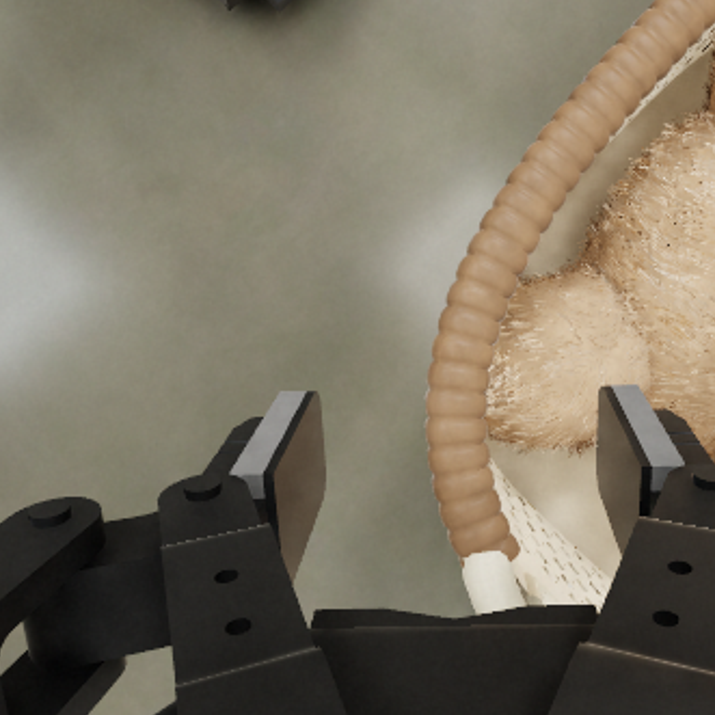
### Depth to the point at (152, 633), please.
about 11.7 cm

### Judging by depth only, is the point at (711, 251) nearer to the viewer than the point at (487, 268)?
no

### Q: distance between the point at (268, 57) and the point at (646, 65)?
about 18.5 cm

### So which is further, the point at (268, 57) or the point at (480, 284)?
the point at (268, 57)

### I need the depth offset of the point at (560, 422) relative to the point at (646, 65), please.
about 8.6 cm

### Based on this photo, what's the distance between the point at (152, 633) and the point at (487, 268)?
about 9.8 cm

